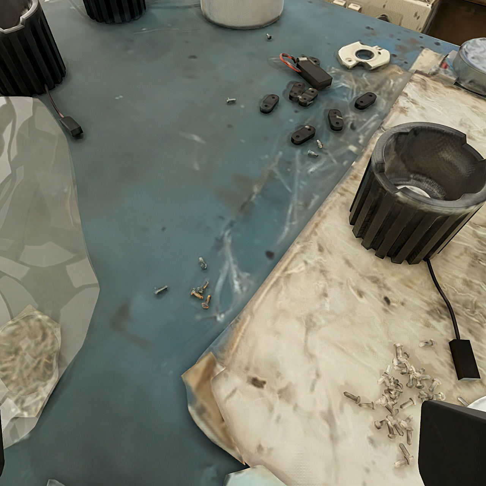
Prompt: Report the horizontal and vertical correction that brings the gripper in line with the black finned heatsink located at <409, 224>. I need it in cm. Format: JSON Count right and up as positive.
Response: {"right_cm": 9.3, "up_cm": 3.0}

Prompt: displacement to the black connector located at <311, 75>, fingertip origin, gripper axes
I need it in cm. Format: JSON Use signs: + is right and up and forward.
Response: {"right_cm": 6.4, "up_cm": 14.5, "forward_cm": 26.1}

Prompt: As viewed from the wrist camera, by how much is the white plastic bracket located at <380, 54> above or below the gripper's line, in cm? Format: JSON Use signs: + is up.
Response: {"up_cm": 17.2}

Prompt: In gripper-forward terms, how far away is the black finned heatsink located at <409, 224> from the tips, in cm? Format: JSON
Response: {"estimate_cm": 12.8}

